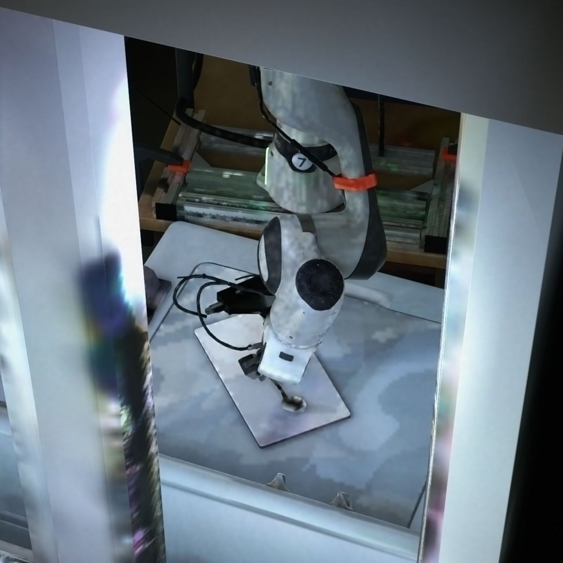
Tell me whether the metal spoon at (x=296, y=402) is closer to the camera than point (x=438, y=549).
No

How much depth separates point (x=246, y=537) from point (x=388, y=288)?
~0.52 m

Work out how far point (x=557, y=137) is from the camera's viewpoint.
~1.20 m

Point (x=557, y=137) and the metal spoon at (x=296, y=402): distance?
~1.32 m

What is the distance between the camera and point (x=513, y=151)?
~1.23 m

Depth comparison between point (x=512, y=507) and point (x=339, y=213): which is farther?
Point (x=339, y=213)

what is distance between point (x=388, y=288) and point (x=513, y=151)
~1.46 m

What is the direct line distance between point (x=339, y=213) and point (x=438, y=549)?
~0.78 m

